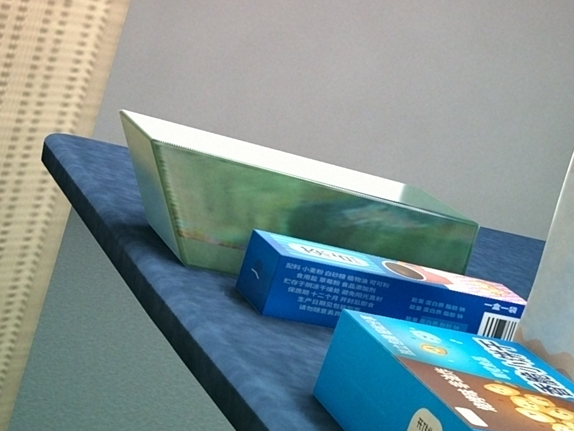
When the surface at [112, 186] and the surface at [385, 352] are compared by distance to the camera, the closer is the surface at [385, 352].
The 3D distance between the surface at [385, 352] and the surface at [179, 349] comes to 19.6 cm.
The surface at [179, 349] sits 82.8 cm from the camera.
